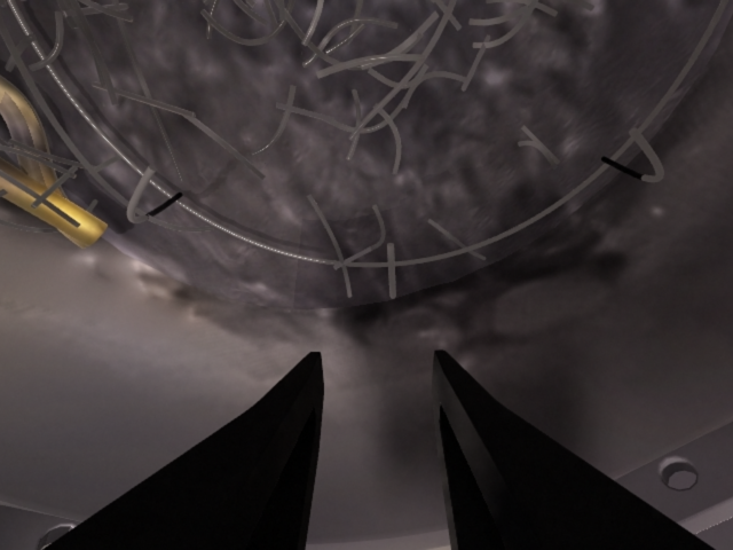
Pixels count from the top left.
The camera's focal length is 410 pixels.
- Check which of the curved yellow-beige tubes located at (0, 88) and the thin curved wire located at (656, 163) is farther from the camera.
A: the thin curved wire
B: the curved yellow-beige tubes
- B
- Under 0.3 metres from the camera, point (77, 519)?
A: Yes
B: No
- A
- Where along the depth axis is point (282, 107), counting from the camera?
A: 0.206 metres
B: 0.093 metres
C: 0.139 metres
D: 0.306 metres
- C
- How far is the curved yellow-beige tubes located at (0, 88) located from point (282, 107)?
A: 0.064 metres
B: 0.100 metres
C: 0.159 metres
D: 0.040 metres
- B
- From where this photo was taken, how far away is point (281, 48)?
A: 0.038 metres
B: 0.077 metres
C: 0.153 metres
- C
